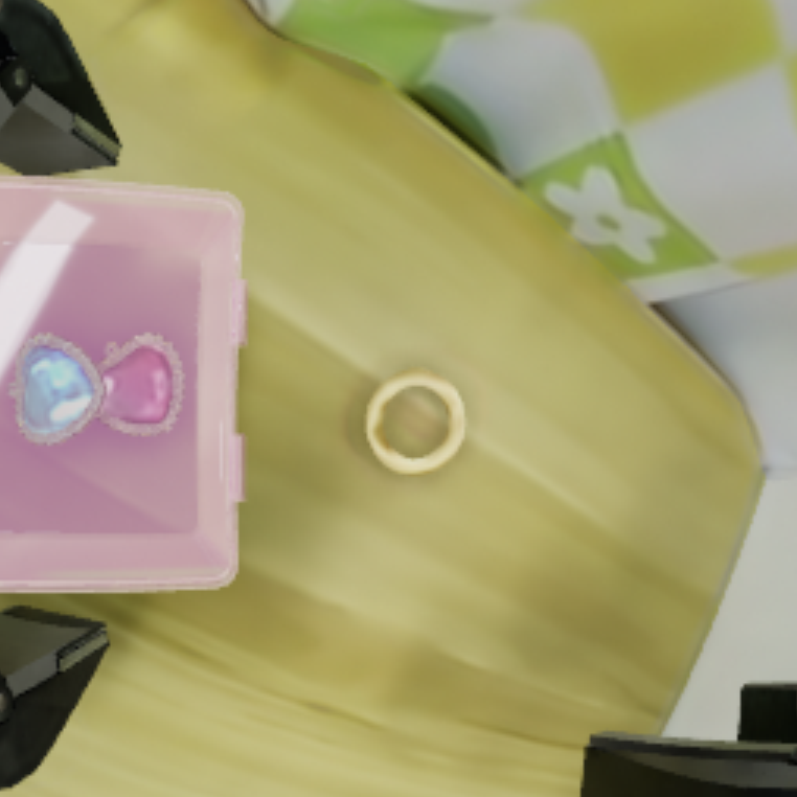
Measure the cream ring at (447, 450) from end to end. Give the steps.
Real span ≈ 4.0 cm
Edges: (415, 367), (415, 476)
Apparent span = 476 - 367 = 109 px
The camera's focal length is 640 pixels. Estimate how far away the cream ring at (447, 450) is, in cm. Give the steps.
Distance from the camera = focal length * real span / apparent span = 640 * 4.0 / 109 = 23.5 cm
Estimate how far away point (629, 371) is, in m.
0.289
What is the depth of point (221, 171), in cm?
20.7
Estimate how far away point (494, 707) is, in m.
0.247
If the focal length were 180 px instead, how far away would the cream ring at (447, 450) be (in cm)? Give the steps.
Distance from the camera = focal length * real span / apparent span = 180 * 4.0 / 109 = 6.6 cm
